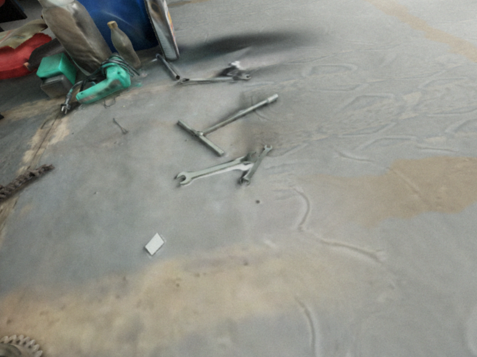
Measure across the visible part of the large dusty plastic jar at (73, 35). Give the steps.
True span ≈ 13.6 cm
Opposite edges: (62, 44), (93, 22)
Span in pixels = √((93 - 62)² + (44 - 22)²) = 38 px
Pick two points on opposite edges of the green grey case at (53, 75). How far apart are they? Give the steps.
True span ≈ 14.8 cm
Opposite edges: (41, 80), (76, 68)
Span in pixels = √((76 - 41)² + (80 - 68)²) = 37 px
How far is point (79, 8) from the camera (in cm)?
64.3
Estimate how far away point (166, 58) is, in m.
0.78
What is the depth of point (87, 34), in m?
0.67
